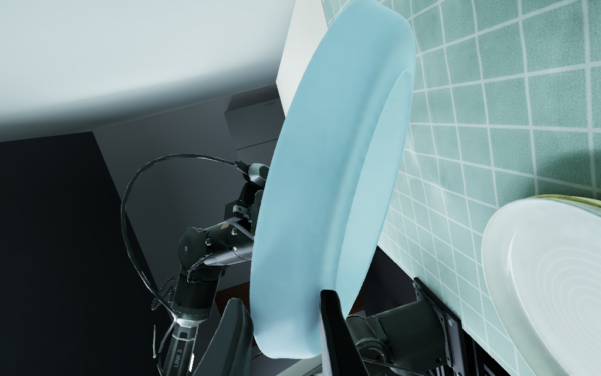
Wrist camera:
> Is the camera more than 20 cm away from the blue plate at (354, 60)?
no
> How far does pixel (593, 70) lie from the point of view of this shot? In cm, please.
around 20 cm
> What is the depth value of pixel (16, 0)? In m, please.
around 0.55 m
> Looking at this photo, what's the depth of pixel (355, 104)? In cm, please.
around 11 cm
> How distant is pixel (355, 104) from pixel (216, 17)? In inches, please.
around 38 in
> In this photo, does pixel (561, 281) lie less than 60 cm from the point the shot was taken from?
yes
